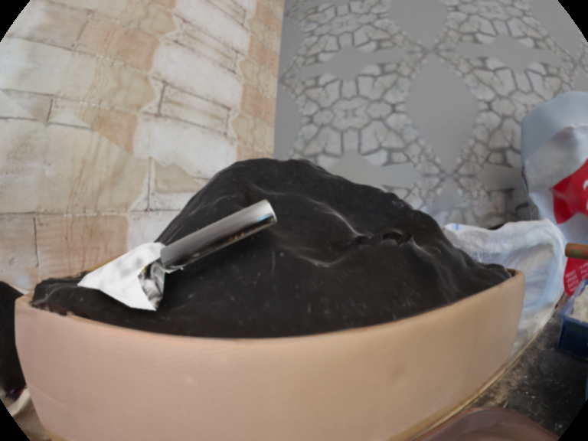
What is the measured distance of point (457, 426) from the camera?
0.096 m

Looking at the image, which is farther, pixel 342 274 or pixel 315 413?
pixel 342 274

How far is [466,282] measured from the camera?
0.625 feet

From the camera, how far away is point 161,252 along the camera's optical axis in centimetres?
13.0

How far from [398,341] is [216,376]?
104 mm

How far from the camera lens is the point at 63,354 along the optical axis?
72 mm

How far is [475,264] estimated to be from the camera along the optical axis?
226mm

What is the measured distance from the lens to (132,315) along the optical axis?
4.28 inches

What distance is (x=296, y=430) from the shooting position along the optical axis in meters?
0.094

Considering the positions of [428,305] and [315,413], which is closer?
[315,413]

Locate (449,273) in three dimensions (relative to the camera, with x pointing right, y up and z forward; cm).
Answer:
(14.4, -4.9, 18.3)

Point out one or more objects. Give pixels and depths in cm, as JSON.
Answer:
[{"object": "scoop", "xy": [138, 289], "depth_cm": 10.3}]

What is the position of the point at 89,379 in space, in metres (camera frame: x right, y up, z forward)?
(-0.111, -0.086, 0.073)

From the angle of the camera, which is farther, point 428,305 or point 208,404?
point 428,305

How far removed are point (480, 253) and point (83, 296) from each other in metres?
0.464

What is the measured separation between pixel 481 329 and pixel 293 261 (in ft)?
0.593

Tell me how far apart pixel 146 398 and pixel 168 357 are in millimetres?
30

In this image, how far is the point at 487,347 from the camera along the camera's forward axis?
0.494 ft
